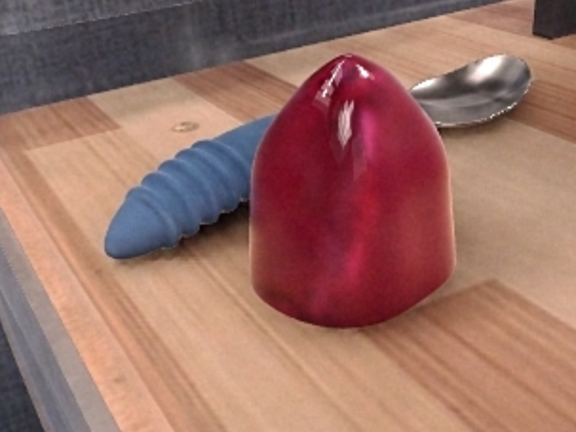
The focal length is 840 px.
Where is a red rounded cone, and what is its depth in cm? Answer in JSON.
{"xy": [360, 157], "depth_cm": 13.8}
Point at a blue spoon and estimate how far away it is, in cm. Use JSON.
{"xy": [192, 176], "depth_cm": 18.1}
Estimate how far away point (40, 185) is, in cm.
22.4
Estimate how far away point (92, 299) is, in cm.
16.8
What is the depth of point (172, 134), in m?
0.250
